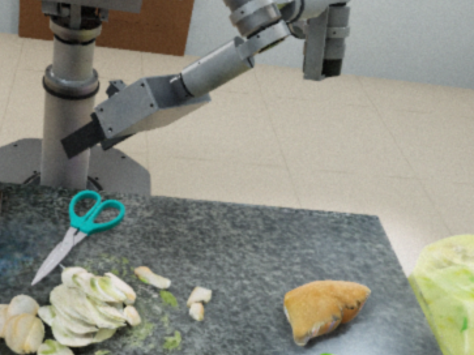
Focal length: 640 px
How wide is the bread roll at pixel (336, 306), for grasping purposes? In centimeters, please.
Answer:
Approx. 7.1 centimeters.
